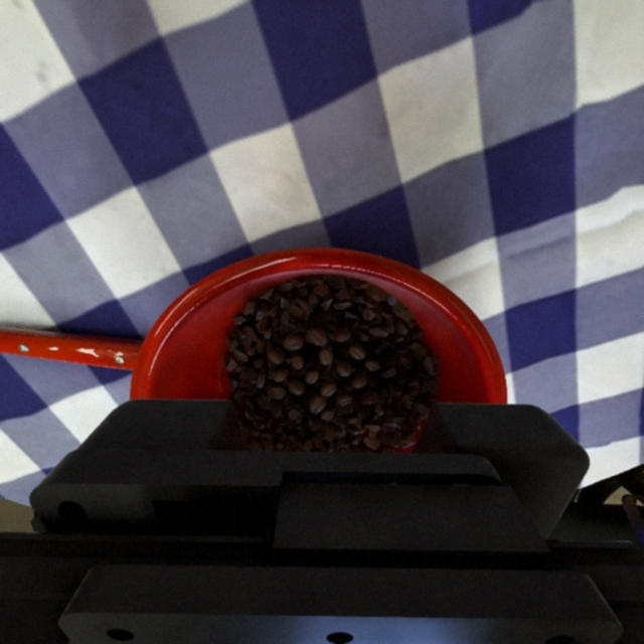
Question: what depth is the spot at pixel [245, 31] at
Measure in cm.
Answer: 12.0 centimetres

Question: camera to the spot at pixel [380, 555] distance pls
Measure in cm.
Answer: 3.1 centimetres

Question: Which is closer to the camera if you compare the red bowl at [451, 334] and the spot at pixel [334, 571]?
Answer: The spot at pixel [334, 571]

